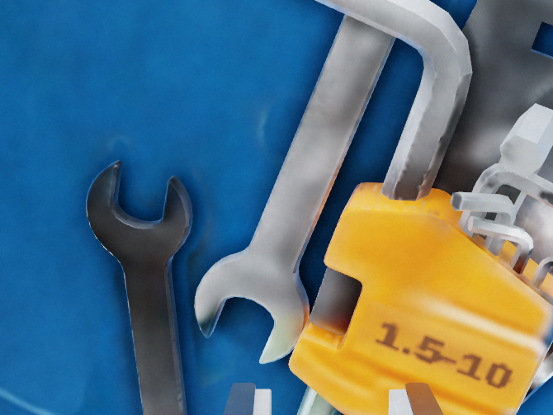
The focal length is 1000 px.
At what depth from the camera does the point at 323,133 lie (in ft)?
0.732

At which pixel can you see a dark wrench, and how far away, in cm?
[151, 260], 24.4 cm

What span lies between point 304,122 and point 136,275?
5.9cm

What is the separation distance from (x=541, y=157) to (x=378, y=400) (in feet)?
0.237

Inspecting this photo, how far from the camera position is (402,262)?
0.699 feet

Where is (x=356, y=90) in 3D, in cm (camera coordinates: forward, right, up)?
(21.8, 1.7, 2.5)

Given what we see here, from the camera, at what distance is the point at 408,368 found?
0.221 m

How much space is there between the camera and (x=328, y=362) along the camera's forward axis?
225 millimetres

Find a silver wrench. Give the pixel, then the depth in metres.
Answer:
(333,113), 0.221 metres

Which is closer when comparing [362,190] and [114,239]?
[362,190]

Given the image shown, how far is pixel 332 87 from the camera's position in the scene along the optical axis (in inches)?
8.64

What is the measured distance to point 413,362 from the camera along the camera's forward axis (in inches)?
8.67

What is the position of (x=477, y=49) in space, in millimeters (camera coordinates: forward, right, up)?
(211, 42, 33)

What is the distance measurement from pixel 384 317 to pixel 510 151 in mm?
52

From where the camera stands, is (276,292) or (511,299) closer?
(511,299)

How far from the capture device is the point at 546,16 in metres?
0.206

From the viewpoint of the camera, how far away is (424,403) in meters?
0.178
